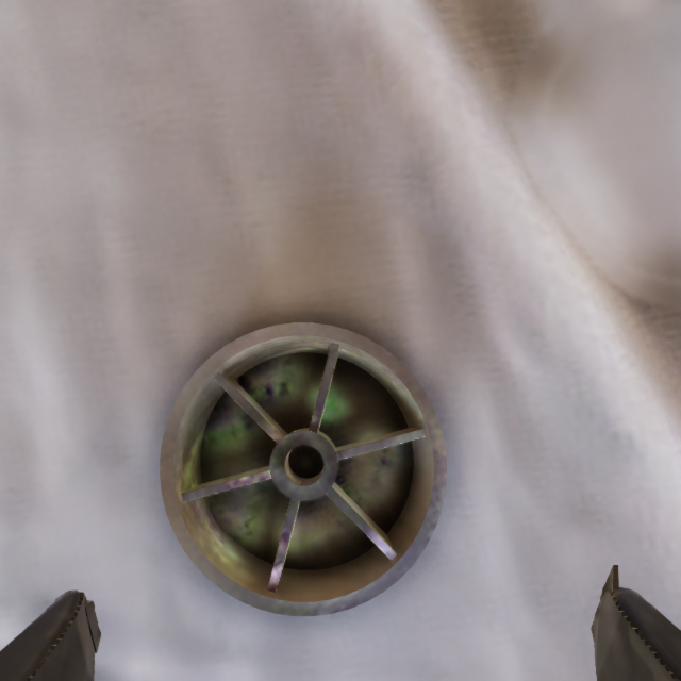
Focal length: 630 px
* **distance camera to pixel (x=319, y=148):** 14.1 cm
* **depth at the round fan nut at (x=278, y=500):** 13.0 cm
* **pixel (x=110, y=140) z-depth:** 14.0 cm
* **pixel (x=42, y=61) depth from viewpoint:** 14.2 cm
